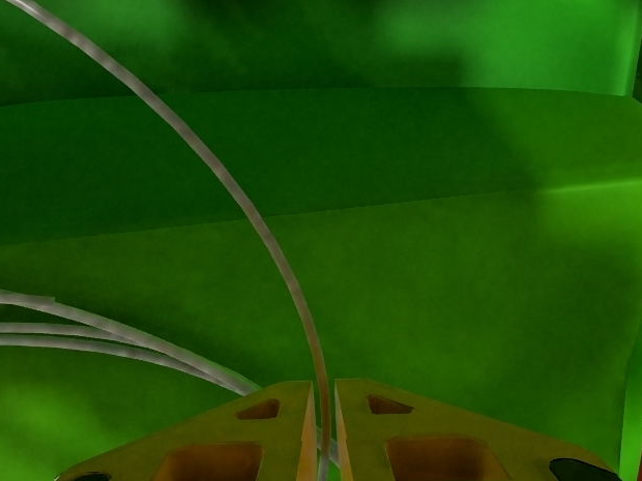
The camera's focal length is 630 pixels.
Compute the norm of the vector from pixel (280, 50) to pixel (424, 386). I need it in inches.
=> 3.9 inches.
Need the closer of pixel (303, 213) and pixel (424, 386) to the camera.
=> Pixel (303, 213).
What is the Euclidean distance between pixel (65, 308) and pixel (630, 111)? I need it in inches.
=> 5.0 inches.
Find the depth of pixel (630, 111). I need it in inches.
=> 5.7 inches.
